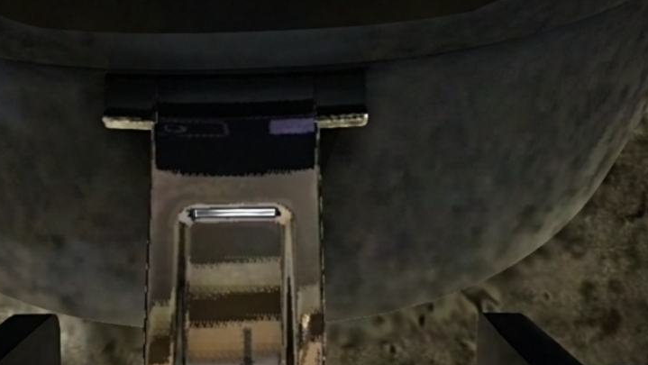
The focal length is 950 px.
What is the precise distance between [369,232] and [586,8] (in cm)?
8.2

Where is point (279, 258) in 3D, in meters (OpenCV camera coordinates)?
(-0.008, 0.013, 0.162)

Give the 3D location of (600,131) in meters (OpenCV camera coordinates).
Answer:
(0.068, -0.013, 0.235)

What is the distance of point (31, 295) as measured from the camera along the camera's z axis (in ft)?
0.91

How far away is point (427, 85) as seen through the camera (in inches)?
7.17

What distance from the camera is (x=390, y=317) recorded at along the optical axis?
1.072 ft

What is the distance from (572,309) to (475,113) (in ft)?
0.52

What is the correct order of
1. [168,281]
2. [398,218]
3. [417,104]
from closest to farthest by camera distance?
[168,281] → [417,104] → [398,218]

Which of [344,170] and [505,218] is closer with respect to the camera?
[344,170]

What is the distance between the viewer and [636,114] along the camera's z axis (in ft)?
0.84

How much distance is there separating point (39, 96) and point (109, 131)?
0.62 inches

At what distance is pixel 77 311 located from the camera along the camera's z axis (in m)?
0.28

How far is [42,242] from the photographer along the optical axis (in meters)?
0.24

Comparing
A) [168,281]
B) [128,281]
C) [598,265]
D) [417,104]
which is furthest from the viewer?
[598,265]

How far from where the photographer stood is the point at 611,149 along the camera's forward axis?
0.26 m

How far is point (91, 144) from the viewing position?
0.19m

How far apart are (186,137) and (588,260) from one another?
0.697 ft

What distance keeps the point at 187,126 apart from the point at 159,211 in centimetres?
1.7

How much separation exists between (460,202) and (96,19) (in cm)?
10.7

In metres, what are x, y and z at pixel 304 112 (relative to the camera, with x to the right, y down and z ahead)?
(-0.004, -0.013, 0.170)

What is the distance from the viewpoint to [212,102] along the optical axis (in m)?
0.17

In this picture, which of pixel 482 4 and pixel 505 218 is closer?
pixel 482 4

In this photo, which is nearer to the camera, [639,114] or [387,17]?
[387,17]
